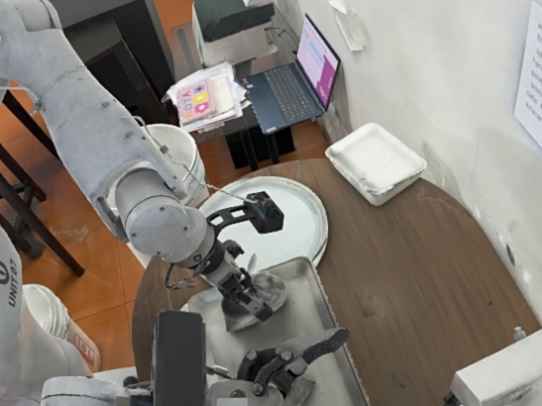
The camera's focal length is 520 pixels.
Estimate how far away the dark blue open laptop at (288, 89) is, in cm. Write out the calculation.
Actual span ≈ 37.7 cm
Opposite edges: (258, 120), (331, 47)
Span in the image = √((331 - 258)² + (120 - 47)²) = 103 px
Distance from the camera = focal length × actual span / span in the image = 520 × 37.7 / 103 = 190.3 cm
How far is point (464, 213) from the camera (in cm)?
109.5
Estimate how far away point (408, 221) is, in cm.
110.4
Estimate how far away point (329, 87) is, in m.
1.805
